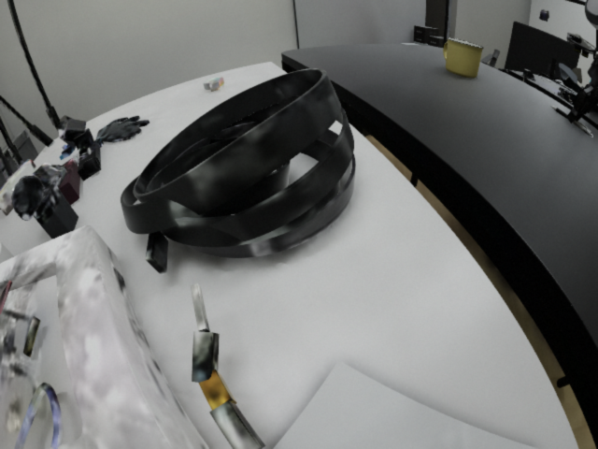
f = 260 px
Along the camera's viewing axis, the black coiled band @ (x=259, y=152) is sixteen centimetres out.
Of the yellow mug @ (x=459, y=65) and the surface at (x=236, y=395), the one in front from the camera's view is the surface at (x=236, y=395).
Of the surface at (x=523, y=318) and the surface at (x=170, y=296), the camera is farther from the surface at (x=523, y=318).
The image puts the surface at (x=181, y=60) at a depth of one hundred ten centimetres.
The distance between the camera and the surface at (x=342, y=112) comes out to twenty centimetres.
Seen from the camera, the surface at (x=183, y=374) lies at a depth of fourteen centimetres.
